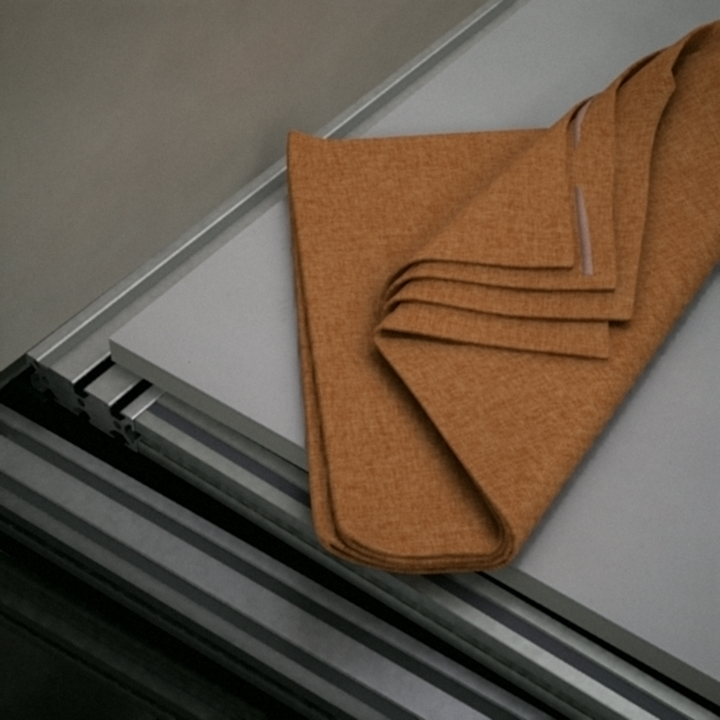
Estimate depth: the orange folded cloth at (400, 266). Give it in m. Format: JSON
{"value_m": 0.981}
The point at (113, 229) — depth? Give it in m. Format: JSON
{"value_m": 1.025}
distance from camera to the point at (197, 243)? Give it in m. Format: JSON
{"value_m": 1.082}
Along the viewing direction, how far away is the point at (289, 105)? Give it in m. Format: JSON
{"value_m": 1.120}
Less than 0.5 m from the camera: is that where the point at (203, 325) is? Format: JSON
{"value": false}
